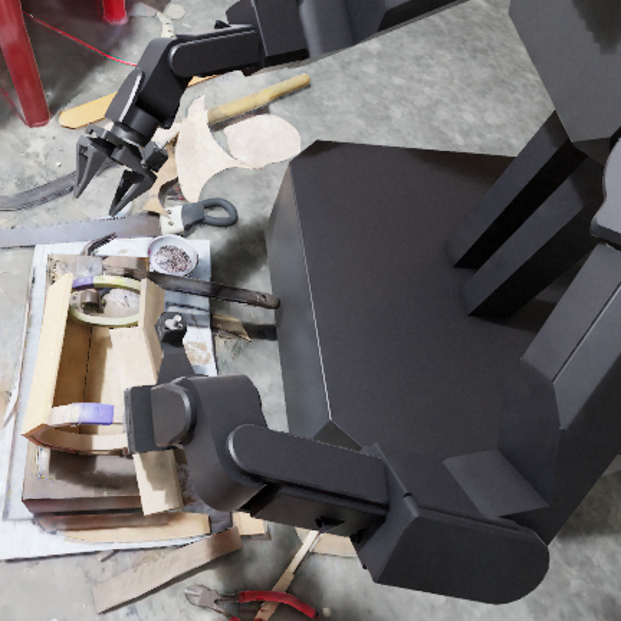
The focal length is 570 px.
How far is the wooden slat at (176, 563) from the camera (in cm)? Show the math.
True span: about 23.0 cm
Endpoints: (95, 600), (240, 535)
Span in pixels = sqrt((240 - 95)^2 + (600 - 535)^2) = 159 px
Distance from the camera = focal length * true span / span in pixels = 570 * 23.0 / 159 = 82.5 cm
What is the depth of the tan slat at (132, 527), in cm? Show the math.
True span: about 23.4 cm
Endpoints: (56, 530), (209, 525)
Span in pixels = sqrt((209 - 56)^2 + (530 - 525)^2) = 153 px
Distance from the camera = focal length * true span / span in pixels = 570 * 23.4 / 153 = 87.2 cm
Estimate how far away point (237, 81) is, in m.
1.48
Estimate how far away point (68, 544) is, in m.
0.86
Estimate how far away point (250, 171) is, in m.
1.33
